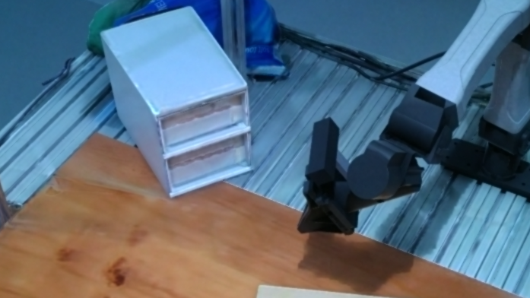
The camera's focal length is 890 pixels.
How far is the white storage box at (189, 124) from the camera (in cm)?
152.9
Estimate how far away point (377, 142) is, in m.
1.101
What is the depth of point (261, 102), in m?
1.699
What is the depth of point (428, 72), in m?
1.151
